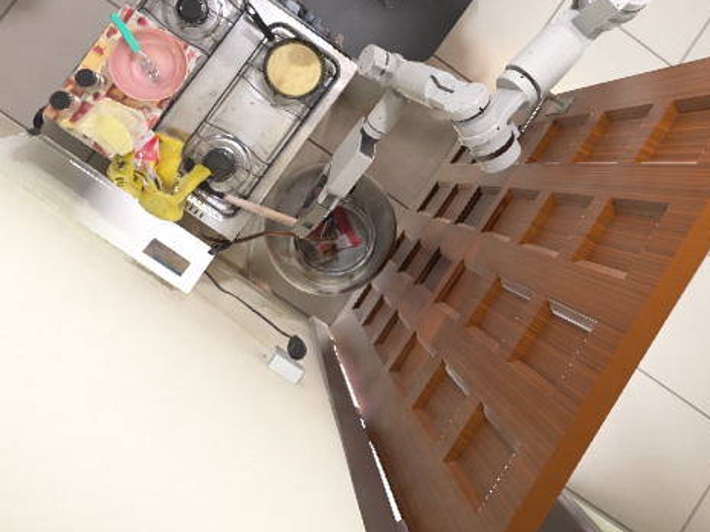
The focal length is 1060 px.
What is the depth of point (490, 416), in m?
1.435
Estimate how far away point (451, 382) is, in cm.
173.5
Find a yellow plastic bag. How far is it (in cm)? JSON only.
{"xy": [156, 201], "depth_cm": 220.5}
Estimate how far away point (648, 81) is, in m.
1.766
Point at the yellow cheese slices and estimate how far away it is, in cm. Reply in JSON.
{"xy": [109, 121], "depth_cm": 225.7}
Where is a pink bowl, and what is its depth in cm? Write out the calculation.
Pixel: (132, 72)
Endpoints: (108, 64), (187, 64)
Size in pixels = 187 − 108 = 79 px
Actual size ≈ 16.0 cm
Distance = focal length × actual size ÷ size in pixels = 1060 × 16.0 ÷ 79 = 214.7 cm
